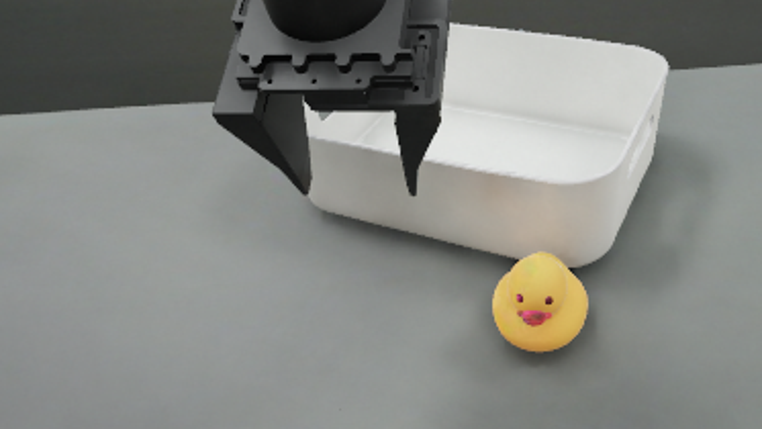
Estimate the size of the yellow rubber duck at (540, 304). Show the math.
Real size ≈ 6.4 cm
Edges: (506, 339), (572, 273)
Apparent size = √((572 − 506)² + (339 − 273)²) = 93 px
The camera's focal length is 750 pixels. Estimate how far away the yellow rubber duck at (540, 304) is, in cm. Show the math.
Distance = focal length × real size / apparent size = 750 × 6.4 / 93 = 51.6 cm
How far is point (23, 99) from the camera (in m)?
1.658
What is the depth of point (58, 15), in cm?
153.4
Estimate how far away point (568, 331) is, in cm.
48.8
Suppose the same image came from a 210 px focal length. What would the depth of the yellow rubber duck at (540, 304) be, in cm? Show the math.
Distance = focal length × real size / apparent size = 210 × 6.4 / 93 = 14.5 cm
